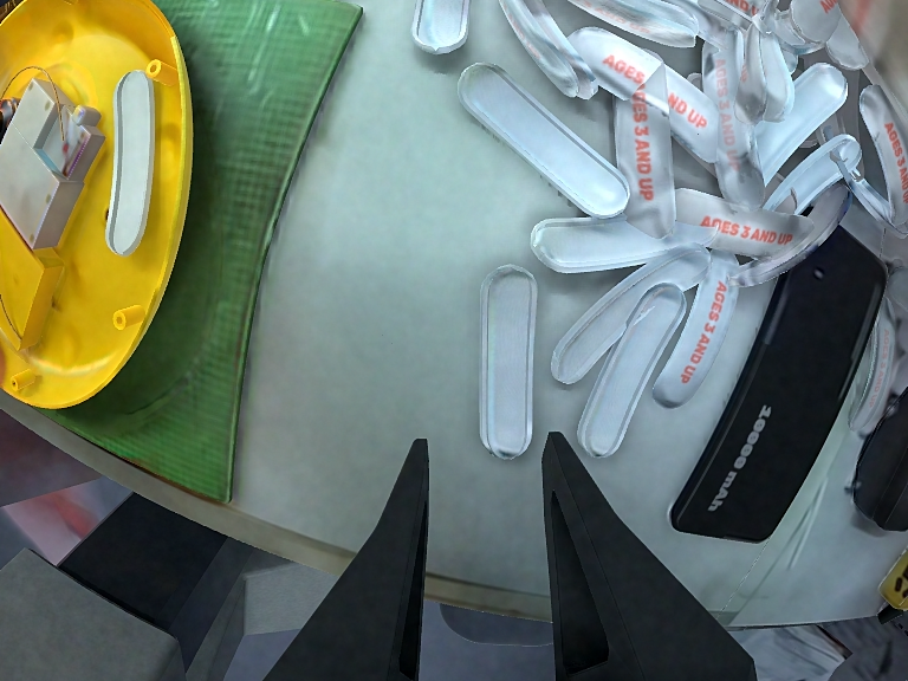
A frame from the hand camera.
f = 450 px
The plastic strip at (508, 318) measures 0.02 metres across.
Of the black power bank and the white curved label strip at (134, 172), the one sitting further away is the black power bank.
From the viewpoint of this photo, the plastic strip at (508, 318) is 0.16 metres away.
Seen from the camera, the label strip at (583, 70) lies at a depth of 0.12 metres.
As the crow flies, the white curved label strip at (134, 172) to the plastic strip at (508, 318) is 0.16 metres.
